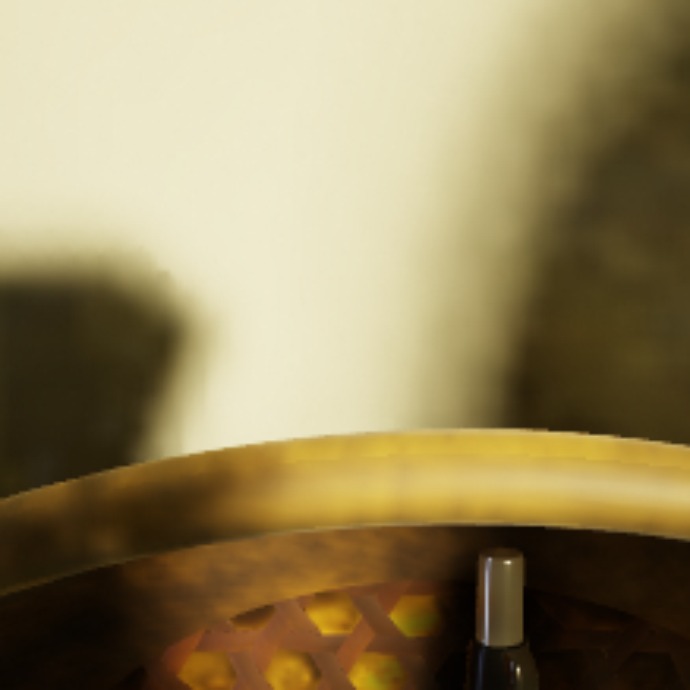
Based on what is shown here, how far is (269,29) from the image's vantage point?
0.343 feet

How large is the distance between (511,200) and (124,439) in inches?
2.94

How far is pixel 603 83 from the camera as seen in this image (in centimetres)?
9.5

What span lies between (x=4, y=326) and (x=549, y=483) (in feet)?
0.325

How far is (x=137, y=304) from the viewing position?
0.111 meters

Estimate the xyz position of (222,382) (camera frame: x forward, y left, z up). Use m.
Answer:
(0.110, 0.018, -0.008)

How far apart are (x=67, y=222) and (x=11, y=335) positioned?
0.068 ft

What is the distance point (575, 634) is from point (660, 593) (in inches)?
0.68

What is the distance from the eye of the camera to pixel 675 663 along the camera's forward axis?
0.089m

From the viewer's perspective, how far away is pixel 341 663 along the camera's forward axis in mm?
101

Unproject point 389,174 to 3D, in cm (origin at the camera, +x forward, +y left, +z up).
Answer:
(10.2, -0.8, 2.4)

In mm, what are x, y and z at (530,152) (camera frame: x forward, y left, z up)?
(97, -29, 27)

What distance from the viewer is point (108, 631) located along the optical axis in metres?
0.102

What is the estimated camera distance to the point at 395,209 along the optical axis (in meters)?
0.102

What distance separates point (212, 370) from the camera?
0.110 meters

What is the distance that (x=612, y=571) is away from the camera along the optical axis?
0.281ft
